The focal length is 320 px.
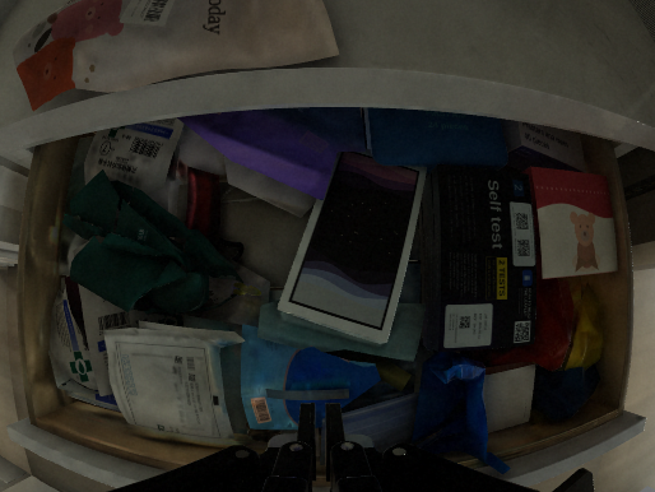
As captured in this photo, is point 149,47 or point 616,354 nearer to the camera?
point 149,47

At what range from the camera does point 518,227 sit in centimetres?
28.1

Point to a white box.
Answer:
[361,249]

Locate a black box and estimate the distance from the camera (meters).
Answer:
(472, 287), 0.273 meters

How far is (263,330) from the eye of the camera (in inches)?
10.57

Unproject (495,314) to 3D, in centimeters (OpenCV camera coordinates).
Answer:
(15.7, 6.4, 27.0)

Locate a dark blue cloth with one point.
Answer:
(562, 397)

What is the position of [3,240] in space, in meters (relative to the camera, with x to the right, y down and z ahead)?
(-0.432, -0.004, 0.272)

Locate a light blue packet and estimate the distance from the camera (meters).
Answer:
(269, 380), 0.272 meters

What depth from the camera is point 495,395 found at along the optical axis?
288mm

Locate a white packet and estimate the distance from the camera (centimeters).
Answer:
[193,403], 26.7 centimeters

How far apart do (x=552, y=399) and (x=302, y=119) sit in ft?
1.335

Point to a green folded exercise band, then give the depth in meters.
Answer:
(153, 268), 0.279 meters

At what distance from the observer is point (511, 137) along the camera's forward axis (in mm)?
303

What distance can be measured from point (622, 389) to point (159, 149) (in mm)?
625

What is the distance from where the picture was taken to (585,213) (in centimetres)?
28.7

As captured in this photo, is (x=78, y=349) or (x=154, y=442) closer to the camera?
(x=154, y=442)

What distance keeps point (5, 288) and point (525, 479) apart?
1986mm

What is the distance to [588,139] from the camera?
0.317 meters

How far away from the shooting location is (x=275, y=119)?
11.30 inches

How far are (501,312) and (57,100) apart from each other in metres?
0.416

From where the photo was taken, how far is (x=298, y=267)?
0.893 ft

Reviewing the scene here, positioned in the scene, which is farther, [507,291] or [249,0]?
[507,291]
